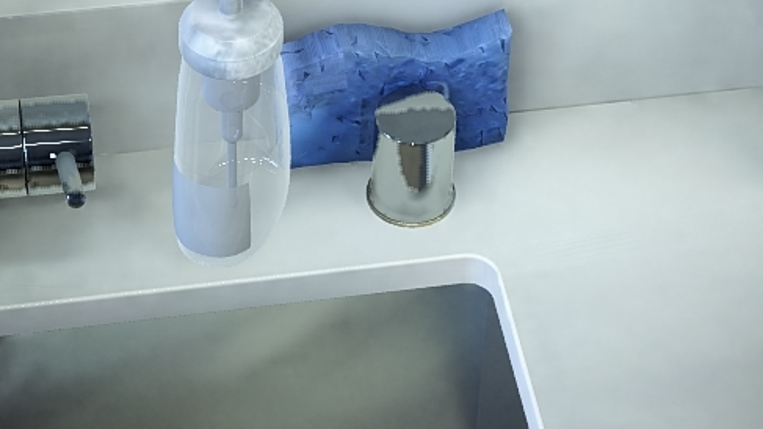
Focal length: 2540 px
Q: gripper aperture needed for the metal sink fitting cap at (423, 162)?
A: 1.5 inches
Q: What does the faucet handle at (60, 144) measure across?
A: 1.2 inches
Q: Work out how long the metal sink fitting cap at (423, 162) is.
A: 2.7 inches
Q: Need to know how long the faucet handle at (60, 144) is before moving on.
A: 1.8 inches
